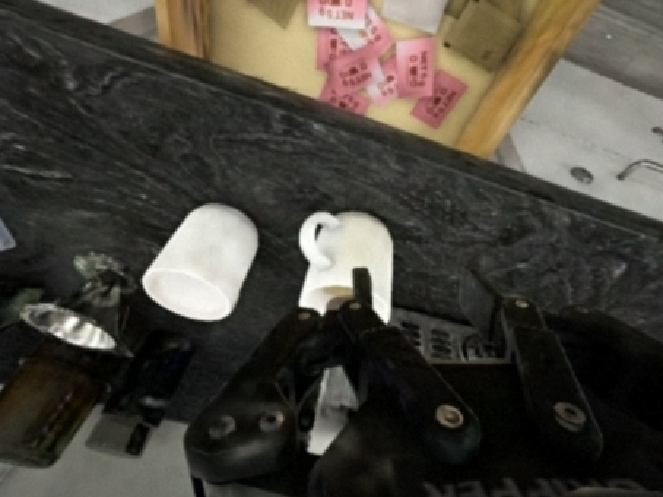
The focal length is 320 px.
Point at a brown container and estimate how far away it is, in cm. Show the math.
Pixel: (56, 385)
Edge pixels: (10, 378), (80, 429)
Span in the image = sqrt((80 - 10)^2 + (429 - 378)^2) = 87 px
Real span: about 10.7 cm
Distance = focal length * real span / span in the image = 320 * 10.7 / 87 = 39.4 cm
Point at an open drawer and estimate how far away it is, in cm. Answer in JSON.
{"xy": [488, 122], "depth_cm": 33.0}
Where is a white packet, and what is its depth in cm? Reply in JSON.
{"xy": [419, 5], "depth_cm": 30.6}
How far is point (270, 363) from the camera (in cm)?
8.9
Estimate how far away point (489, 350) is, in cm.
36.6
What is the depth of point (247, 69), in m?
0.37
